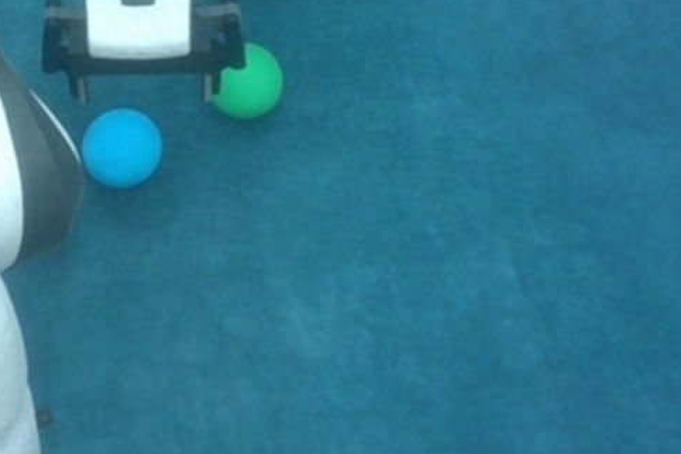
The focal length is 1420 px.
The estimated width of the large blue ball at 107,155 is 62 mm.
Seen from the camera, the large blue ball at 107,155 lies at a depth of 1094 mm.
